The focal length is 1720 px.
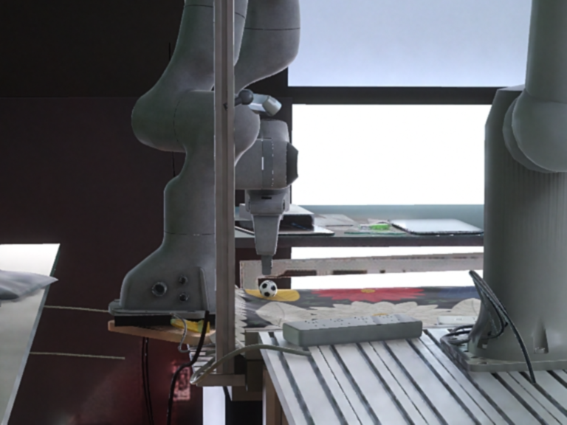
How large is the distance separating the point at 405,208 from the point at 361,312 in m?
1.561

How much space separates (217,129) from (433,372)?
53.0 centimetres

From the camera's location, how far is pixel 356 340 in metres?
2.550

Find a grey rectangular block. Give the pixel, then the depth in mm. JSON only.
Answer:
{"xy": [355, 331], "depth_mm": 2547}

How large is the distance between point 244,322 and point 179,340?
5.62 inches

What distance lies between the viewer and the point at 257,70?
318.3 cm

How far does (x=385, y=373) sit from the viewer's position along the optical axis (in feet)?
7.688

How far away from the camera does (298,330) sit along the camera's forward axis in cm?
251.9

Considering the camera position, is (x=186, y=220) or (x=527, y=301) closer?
(x=527, y=301)

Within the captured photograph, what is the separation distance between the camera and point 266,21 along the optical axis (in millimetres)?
3157

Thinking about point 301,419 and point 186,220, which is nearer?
point 301,419

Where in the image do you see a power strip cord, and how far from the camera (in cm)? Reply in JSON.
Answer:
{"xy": [247, 347], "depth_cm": 251.5}

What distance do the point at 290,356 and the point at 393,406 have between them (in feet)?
1.117

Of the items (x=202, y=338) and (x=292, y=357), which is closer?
(x=292, y=357)

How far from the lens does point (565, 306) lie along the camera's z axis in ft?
7.835

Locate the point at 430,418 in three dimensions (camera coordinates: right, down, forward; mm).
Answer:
(179, 250, 2088)

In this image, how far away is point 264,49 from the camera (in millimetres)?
3169

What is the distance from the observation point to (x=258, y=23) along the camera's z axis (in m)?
3.162

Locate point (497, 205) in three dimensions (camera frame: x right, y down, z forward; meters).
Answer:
(0.297, -0.010, 2.383)
